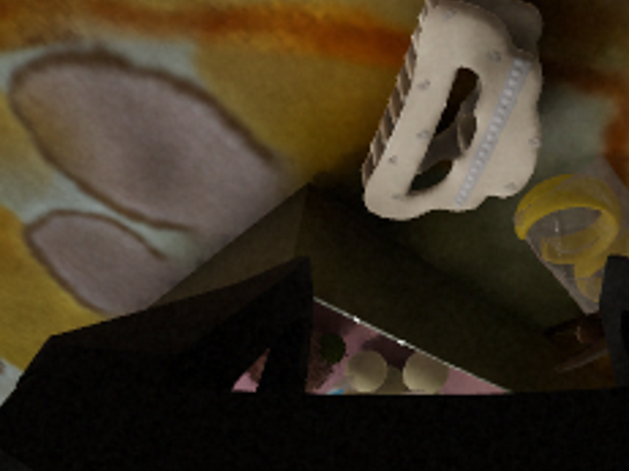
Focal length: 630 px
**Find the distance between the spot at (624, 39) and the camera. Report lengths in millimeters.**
154 millimetres

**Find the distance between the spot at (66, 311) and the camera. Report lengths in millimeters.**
276 millimetres

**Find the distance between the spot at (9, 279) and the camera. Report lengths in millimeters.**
261 millimetres

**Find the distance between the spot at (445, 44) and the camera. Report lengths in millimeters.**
133 millimetres

